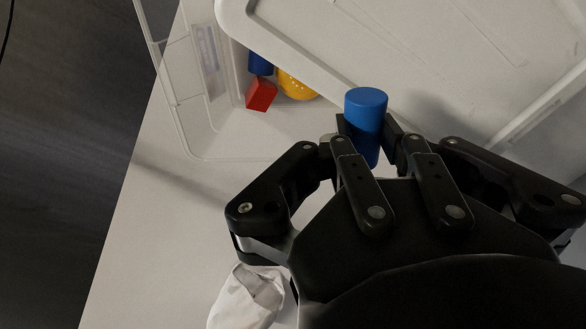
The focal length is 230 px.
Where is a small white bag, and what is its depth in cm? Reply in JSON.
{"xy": [242, 305], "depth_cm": 55.0}
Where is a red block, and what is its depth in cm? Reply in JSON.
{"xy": [263, 92], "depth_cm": 30.3}
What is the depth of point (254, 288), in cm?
60.9
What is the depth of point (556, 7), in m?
0.194
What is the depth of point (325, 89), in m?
0.214
